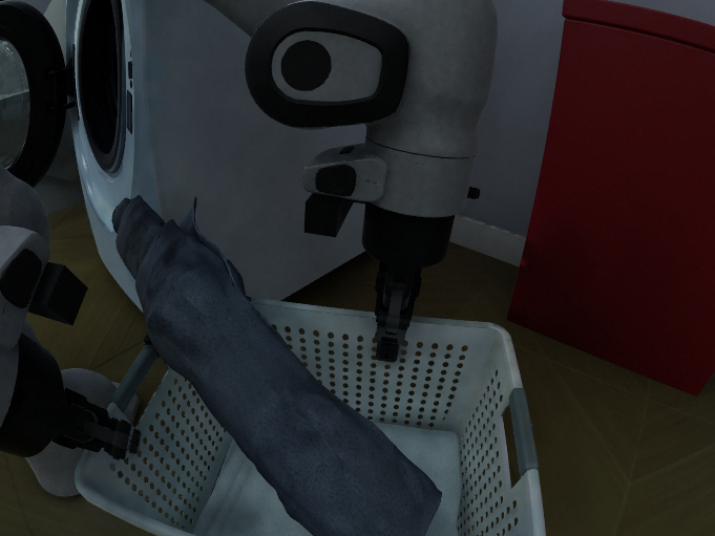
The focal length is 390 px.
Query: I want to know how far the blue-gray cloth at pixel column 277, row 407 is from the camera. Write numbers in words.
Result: twenty-eight centimetres
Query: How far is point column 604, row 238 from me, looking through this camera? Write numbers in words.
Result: fifty-four centimetres
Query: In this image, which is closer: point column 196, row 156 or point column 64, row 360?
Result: point column 196, row 156
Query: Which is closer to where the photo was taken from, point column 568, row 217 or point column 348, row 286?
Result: point column 568, row 217
